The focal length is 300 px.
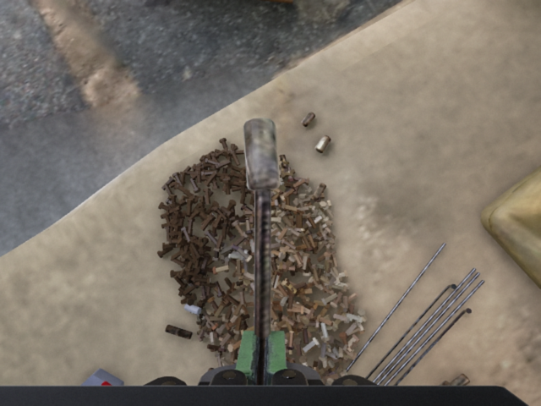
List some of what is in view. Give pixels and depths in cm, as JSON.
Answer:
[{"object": "dark spoke", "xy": [425, 311], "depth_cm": 23.3}]

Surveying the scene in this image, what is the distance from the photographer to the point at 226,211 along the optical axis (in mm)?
227

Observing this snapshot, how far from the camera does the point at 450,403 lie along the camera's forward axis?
24 millimetres

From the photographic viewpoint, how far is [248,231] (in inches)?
8.74

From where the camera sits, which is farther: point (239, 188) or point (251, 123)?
point (239, 188)

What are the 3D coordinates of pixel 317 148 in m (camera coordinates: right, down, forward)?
(0.038, -0.044, 0.239)

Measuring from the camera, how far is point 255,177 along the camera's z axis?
0.136 meters

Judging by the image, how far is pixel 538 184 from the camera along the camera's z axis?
0.214 meters

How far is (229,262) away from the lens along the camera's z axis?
0.757ft

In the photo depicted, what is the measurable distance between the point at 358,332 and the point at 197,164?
18.4cm

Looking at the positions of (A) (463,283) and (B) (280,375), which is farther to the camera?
(A) (463,283)

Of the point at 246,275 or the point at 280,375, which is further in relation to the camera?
the point at 246,275

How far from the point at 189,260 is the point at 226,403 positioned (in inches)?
8.49

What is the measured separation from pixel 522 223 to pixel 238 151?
20.5cm

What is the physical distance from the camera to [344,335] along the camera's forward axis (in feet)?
0.743

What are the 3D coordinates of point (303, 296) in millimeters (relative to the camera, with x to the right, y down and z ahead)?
(26, 72, 228)

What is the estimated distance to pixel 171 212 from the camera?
0.237 m

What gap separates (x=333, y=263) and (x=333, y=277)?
0.010 metres
